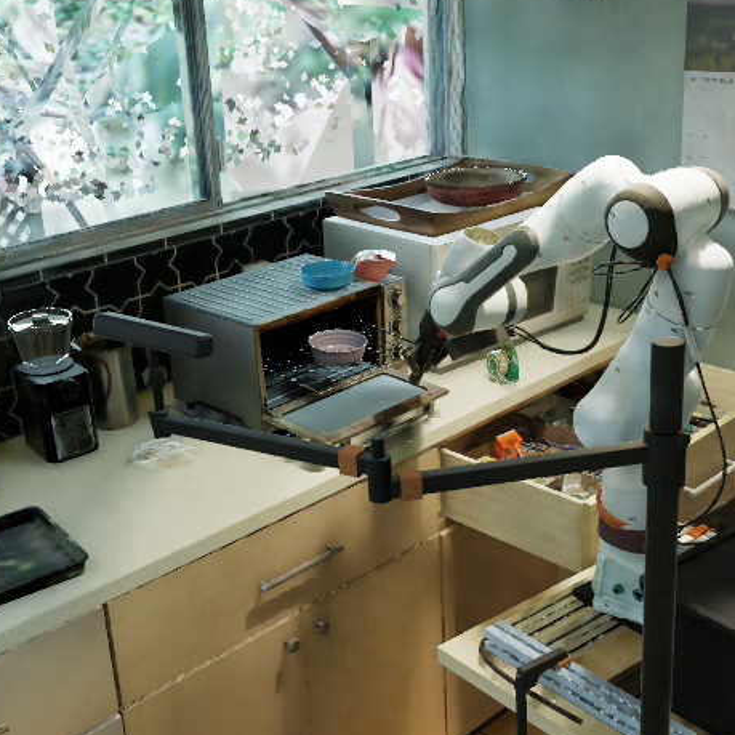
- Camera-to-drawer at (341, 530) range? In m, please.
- Around 2.21 meters.
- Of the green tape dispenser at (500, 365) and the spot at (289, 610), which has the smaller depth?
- The spot at (289, 610).
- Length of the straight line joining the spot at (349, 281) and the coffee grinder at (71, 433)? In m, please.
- Around 0.64 meters.
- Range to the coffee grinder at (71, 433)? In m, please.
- Around 2.25 meters.
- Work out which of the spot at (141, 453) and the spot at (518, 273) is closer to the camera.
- The spot at (518, 273).
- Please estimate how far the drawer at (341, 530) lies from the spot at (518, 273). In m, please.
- Around 0.67 meters.
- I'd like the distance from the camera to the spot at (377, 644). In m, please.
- Around 2.37 meters.
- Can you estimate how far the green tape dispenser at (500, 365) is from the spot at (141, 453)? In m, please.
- Around 0.79 meters.
